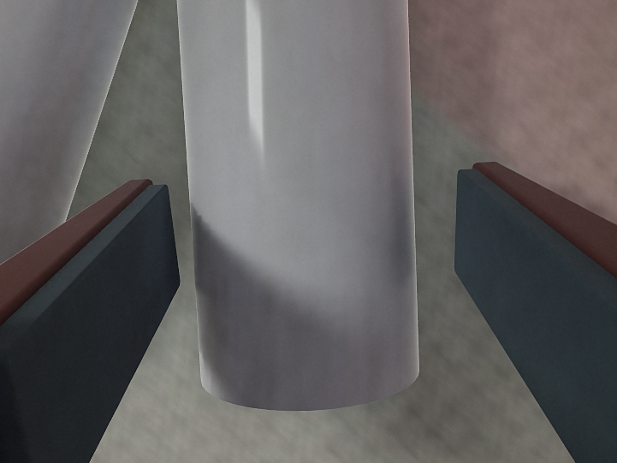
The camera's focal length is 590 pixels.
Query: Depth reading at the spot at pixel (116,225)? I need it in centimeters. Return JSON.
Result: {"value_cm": 8.0}
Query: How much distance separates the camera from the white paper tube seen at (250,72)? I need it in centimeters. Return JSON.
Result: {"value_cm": 8.7}
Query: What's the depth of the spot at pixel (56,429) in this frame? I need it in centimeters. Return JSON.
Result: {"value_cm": 5.6}
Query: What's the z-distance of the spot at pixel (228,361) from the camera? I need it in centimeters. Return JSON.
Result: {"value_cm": 9.4}
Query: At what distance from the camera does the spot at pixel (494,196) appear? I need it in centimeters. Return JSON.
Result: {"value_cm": 8.5}
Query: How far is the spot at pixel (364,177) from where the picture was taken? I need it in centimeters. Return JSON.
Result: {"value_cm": 9.0}
